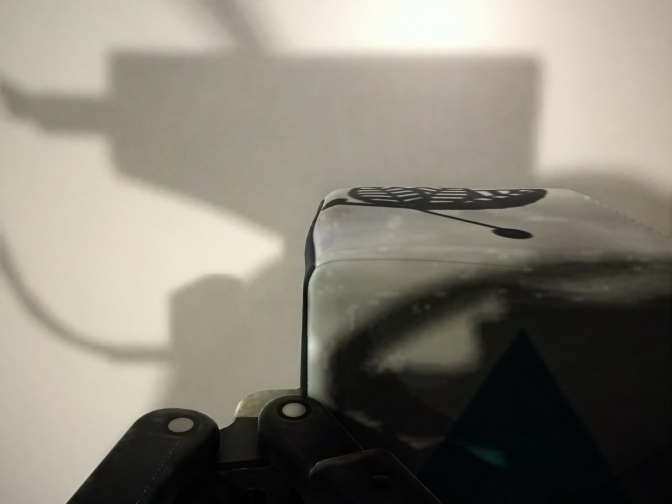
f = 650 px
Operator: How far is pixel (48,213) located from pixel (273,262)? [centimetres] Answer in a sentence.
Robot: distance from pixel (48,213) to pixel (273,262) is roughly 8.8 centimetres
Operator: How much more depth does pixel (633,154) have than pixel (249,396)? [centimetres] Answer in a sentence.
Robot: The front-to-back separation from pixel (249,396) back to pixel (633,154) is 10.9 centimetres.
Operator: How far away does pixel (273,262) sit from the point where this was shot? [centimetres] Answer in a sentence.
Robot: In this image, the depth of pixel (273,262) is roughly 25.1 centimetres.
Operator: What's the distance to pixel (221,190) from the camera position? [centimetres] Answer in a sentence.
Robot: The camera sees pixel (221,190) at a depth of 24.4 centimetres.
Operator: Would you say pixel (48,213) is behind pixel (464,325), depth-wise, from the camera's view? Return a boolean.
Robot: True
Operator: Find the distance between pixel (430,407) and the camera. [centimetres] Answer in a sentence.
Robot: From where the picture was taken, pixel (430,407) is about 11.7 centimetres away.
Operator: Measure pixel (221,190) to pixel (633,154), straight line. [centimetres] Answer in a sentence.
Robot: distance from pixel (221,190) to pixel (633,154) is roughly 15.1 centimetres
